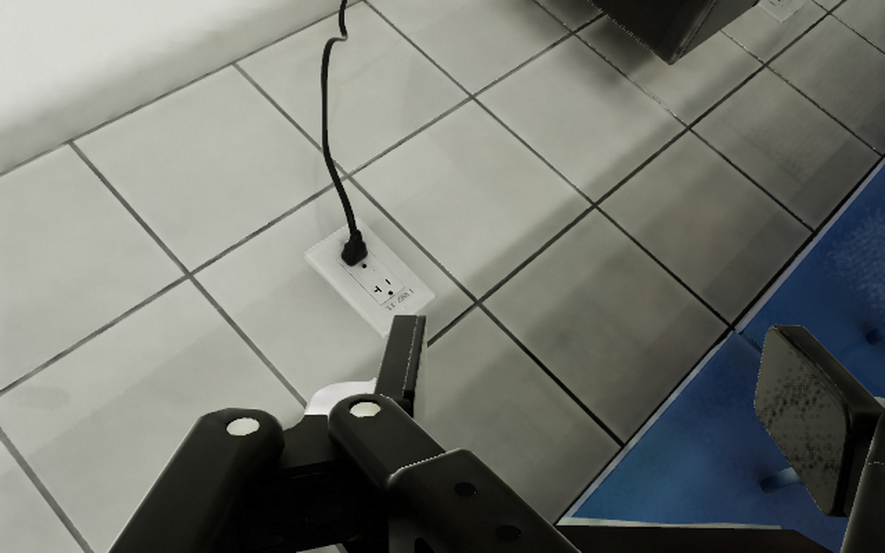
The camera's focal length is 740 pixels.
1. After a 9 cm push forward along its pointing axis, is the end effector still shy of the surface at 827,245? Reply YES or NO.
YES
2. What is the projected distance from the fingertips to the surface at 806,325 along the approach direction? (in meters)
about 0.175 m
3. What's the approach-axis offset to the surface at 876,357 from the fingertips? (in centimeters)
about 16.9 cm
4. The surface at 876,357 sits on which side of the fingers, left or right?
right
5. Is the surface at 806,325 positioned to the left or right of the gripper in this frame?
right
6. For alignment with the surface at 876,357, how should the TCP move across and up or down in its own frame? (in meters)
right: 0.169 m, down: 0.088 m
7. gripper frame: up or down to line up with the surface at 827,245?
down
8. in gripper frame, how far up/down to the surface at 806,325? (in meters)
down: 0.074 m
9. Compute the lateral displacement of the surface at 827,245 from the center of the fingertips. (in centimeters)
right: 16.0 cm
